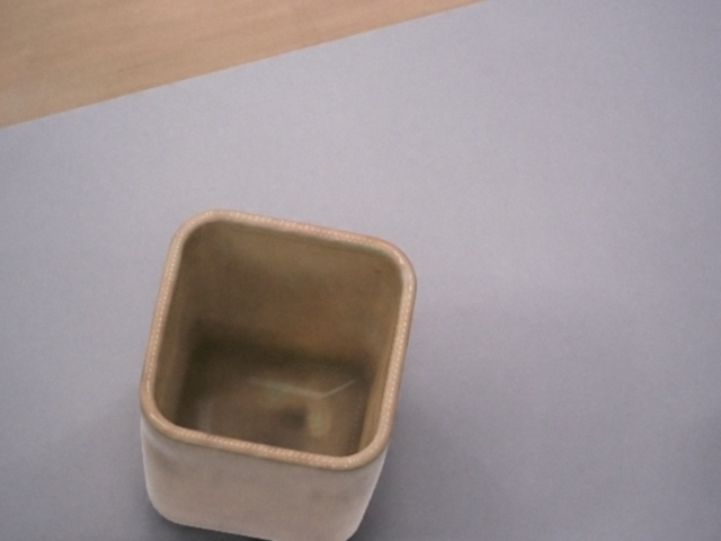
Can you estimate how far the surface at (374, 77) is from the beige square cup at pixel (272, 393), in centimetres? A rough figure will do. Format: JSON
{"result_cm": 14}

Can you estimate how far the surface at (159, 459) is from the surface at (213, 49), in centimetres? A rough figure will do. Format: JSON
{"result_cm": 23}

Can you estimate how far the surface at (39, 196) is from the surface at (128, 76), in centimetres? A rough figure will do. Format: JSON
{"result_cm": 7}

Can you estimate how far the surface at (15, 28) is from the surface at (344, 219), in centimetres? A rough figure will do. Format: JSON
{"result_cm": 16}

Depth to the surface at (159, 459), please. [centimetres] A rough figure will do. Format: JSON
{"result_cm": 60}

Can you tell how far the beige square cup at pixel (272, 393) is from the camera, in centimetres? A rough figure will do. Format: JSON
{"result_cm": 69}

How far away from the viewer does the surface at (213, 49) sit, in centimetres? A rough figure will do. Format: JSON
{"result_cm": 78}

